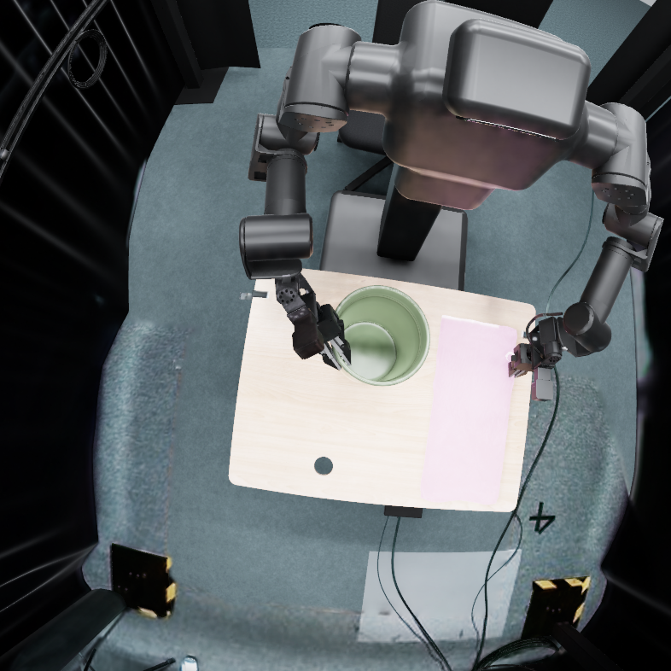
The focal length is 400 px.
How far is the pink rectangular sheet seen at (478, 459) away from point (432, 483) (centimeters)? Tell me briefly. My estimate is 14.2 cm.
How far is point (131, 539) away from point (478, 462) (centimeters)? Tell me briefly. My estimate is 157.0 cm.
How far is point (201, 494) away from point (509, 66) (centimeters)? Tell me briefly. My estimate is 175.2 cm.
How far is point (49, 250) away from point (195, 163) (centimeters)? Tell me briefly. My estimate is 98.1 cm.
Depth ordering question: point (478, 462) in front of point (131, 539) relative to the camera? Yes
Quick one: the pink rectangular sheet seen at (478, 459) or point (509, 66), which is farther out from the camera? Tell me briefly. I think the pink rectangular sheet seen at (478, 459).
